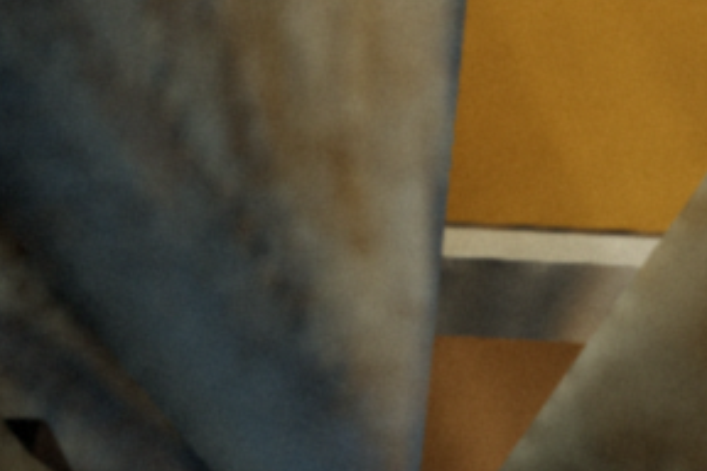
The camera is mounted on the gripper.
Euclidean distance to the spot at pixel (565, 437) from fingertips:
14 cm
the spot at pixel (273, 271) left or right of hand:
Left
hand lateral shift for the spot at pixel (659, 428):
Right: 4 cm
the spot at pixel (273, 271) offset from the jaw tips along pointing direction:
3 cm
